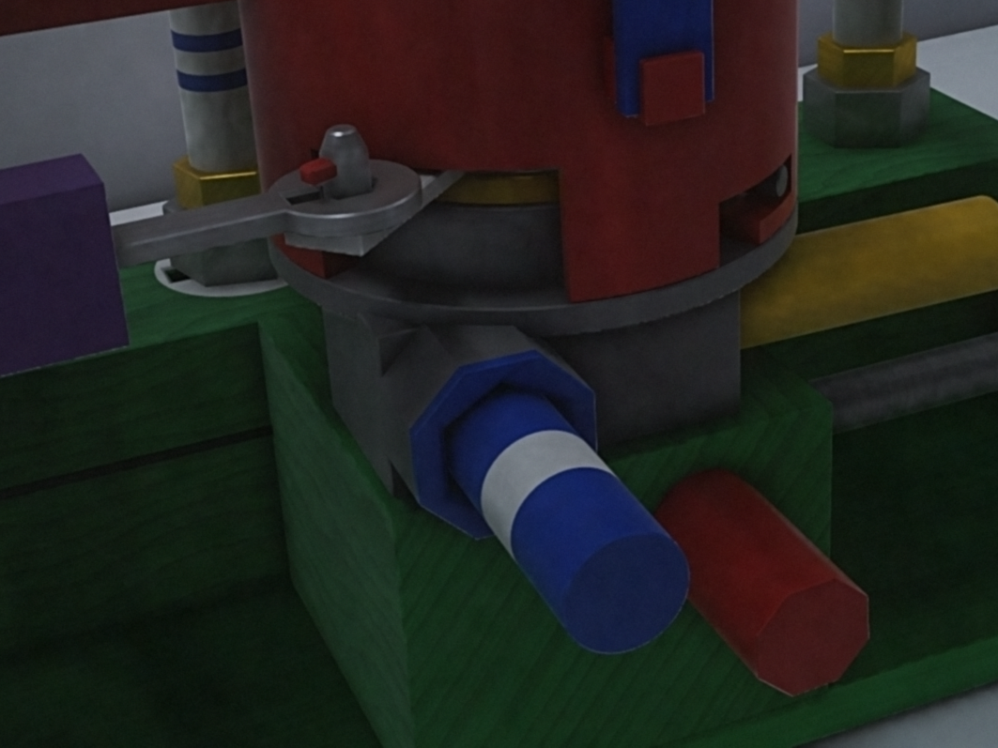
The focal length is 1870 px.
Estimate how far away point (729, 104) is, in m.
0.246
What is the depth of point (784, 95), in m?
0.258
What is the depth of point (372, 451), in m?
0.264
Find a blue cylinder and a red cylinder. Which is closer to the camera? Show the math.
Blue cylinder: pixel (531, 453), depth ≈ 22.6 cm
Red cylinder: pixel (733, 572), depth ≈ 25.3 cm
Compare the depths: 22.6 < 25.3
Closer to the camera: blue cylinder
